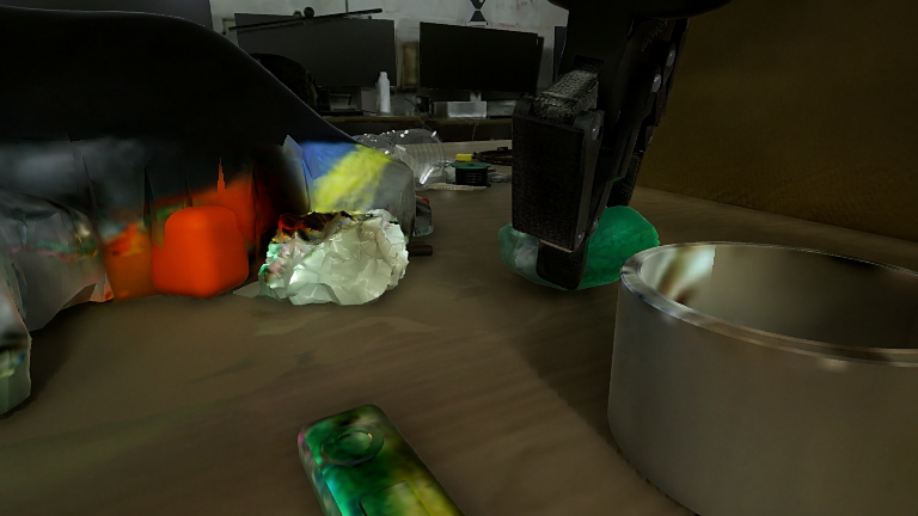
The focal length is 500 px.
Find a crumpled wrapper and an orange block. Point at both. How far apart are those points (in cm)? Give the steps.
Crumpled wrapper: pixel (378, 252), depth ≈ 27.7 cm
Orange block: pixel (214, 258), depth ≈ 25.8 cm
Difference in the image plane ≈ 8.1 cm
Depth difference = 27.7 − 25.8 = 1.9 cm
Straight-line distance = √(difference in the image plane² + depth difference²) = √(8.1² + 1.9²) = 8.3 cm
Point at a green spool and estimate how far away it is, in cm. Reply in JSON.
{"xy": [478, 173], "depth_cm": 59.2}
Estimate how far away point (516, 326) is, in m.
0.230
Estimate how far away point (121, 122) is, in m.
0.245
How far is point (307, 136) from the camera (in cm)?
29.6
